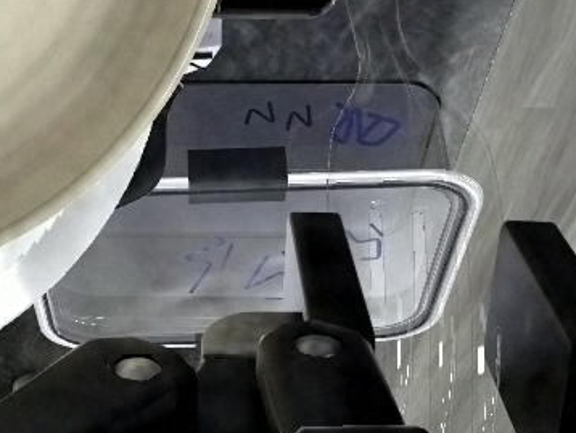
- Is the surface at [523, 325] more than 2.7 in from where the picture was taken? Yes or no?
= yes
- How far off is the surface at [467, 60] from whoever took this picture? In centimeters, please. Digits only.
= 70.9
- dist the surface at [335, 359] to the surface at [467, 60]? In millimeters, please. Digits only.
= 605
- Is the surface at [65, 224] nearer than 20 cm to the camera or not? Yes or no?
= no
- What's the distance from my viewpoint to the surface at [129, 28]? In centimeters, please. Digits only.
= 32.2
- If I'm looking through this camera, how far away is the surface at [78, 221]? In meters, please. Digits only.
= 0.361
